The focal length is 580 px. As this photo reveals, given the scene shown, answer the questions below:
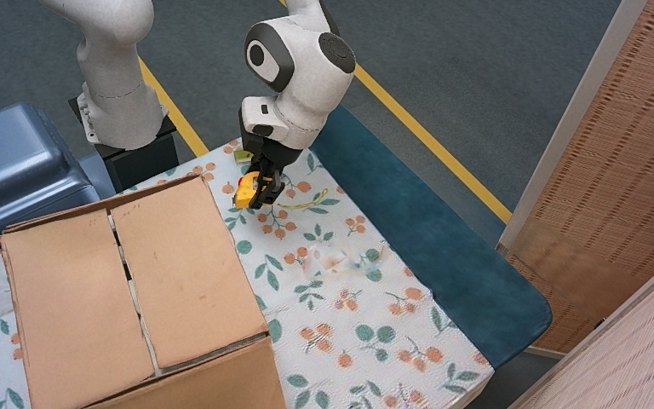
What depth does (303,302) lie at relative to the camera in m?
1.068

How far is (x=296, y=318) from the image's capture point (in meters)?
1.051

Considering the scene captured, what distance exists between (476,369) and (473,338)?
58 millimetres

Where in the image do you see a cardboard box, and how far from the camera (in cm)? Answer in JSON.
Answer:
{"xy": [106, 358], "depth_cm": 81.4}

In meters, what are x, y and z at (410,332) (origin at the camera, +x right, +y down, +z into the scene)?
(0.150, 0.231, 1.046)

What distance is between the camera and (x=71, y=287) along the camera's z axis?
0.873 m

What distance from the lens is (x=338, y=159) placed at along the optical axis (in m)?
1.278

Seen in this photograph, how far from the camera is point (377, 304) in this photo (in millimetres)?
1074

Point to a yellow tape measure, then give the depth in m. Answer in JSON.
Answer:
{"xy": [250, 183], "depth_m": 1.063}

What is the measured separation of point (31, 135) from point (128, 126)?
0.211 meters

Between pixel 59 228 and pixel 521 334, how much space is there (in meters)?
0.819

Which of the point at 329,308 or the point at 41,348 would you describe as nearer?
the point at 41,348

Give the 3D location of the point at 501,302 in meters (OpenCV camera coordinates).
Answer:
(0.330, 0.185, 1.094)

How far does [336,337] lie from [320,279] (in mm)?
120

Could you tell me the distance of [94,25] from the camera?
97.8cm

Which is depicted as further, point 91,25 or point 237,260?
point 91,25

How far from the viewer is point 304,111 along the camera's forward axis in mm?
896

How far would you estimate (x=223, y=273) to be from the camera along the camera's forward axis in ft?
2.936

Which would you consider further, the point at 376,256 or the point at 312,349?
the point at 376,256
